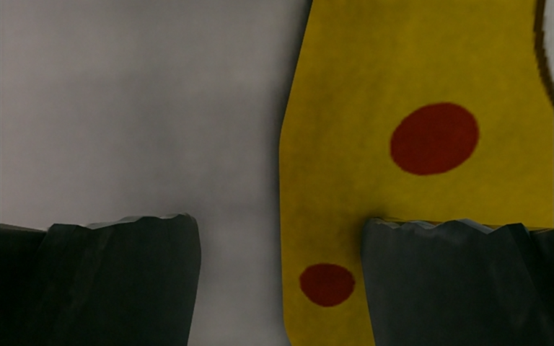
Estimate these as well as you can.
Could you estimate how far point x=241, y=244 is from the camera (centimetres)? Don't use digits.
thirteen centimetres
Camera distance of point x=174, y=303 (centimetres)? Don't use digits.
nine centimetres
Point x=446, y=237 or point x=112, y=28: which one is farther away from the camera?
point x=112, y=28
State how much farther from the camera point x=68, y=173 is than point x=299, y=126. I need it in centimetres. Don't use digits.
two centimetres
